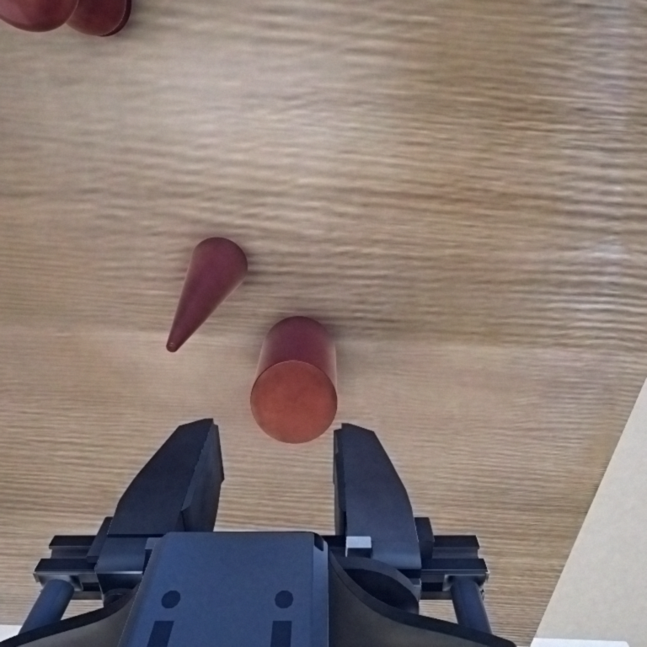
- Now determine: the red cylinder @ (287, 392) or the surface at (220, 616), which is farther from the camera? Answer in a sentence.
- The red cylinder @ (287, 392) is the farther one.
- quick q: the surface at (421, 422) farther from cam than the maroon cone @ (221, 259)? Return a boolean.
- true
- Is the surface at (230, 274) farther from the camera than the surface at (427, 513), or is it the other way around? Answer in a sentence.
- The surface at (427, 513) sits farther back.
